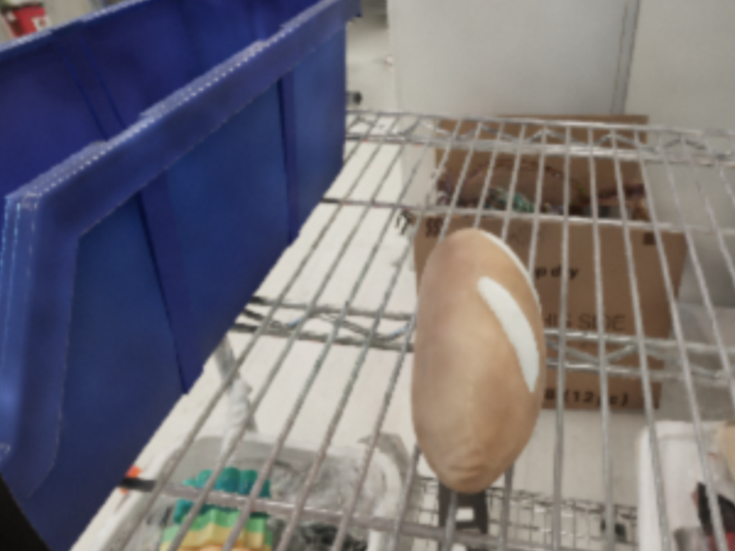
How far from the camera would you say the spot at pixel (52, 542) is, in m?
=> 0.228 metres
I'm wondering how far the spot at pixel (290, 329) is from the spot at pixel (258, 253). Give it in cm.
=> 5.2 centimetres
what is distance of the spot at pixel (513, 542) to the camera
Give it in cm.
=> 21.7 centimetres
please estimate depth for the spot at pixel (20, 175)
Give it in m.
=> 0.319 metres
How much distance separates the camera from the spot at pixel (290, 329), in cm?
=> 35.3 centimetres
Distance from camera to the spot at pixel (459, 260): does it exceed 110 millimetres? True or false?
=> True
